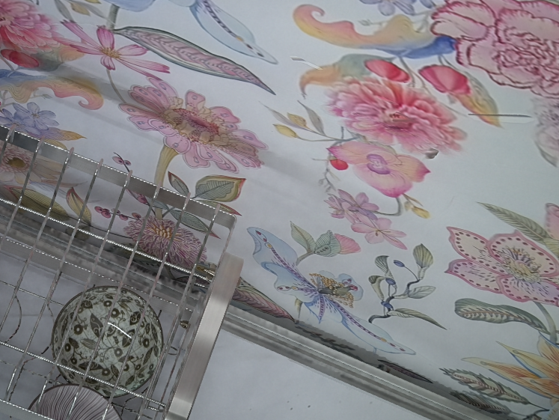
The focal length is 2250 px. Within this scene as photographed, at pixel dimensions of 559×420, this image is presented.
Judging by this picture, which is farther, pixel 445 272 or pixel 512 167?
pixel 445 272

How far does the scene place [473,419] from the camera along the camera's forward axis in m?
2.467

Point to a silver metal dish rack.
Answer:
(209, 326)

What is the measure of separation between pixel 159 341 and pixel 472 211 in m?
0.376

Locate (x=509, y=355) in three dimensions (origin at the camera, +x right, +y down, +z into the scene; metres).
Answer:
(0.242, 0.153, 2.371)

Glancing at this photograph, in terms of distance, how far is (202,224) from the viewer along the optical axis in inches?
94.00

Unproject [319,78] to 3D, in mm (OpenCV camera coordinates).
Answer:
(36, -119, 2037)

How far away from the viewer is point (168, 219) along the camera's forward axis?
94.54 inches

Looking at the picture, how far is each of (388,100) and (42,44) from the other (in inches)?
14.54

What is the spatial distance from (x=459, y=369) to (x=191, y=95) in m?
0.493

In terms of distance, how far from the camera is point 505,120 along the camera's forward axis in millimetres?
1975

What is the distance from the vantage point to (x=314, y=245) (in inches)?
92.05

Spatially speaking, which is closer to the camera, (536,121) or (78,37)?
(536,121)

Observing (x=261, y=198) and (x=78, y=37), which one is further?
(x=261, y=198)

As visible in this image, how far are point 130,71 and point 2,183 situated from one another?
13.37 inches

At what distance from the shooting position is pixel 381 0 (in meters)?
1.886

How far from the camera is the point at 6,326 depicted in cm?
239.0

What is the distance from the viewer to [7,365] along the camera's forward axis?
2.373m
